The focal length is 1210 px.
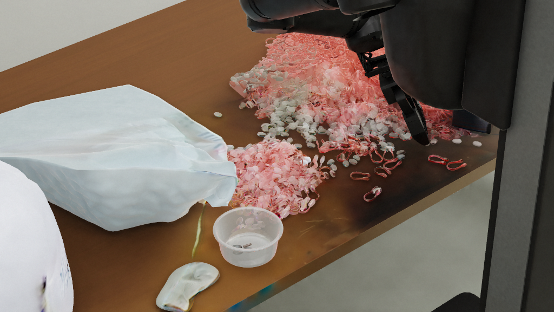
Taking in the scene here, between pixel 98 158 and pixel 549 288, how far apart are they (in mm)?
760

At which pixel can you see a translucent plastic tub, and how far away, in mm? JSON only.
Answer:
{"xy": [246, 219], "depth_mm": 2113}

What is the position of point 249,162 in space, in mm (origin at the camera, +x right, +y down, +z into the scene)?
(-51, 13, 2275)

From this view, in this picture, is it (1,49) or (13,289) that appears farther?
(1,49)

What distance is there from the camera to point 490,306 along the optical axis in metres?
1.974

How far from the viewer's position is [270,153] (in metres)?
2.288

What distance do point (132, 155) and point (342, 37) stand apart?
42.3 cm

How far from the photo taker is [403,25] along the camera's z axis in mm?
1760

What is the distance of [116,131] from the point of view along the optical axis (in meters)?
2.302

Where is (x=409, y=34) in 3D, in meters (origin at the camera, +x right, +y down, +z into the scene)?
(0.192, -0.177, 1.762)

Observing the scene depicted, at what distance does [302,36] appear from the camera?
2.616 m

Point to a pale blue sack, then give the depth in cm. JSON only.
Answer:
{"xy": [105, 179], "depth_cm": 197.3}

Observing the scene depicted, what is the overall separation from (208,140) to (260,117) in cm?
15.5

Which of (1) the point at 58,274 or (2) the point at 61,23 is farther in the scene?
(2) the point at 61,23

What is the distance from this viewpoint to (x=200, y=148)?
2301 mm

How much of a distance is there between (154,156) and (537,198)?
62.4 cm

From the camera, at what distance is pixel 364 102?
2.417 m

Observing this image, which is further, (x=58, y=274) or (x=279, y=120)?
(x=279, y=120)

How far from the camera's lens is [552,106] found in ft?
5.559
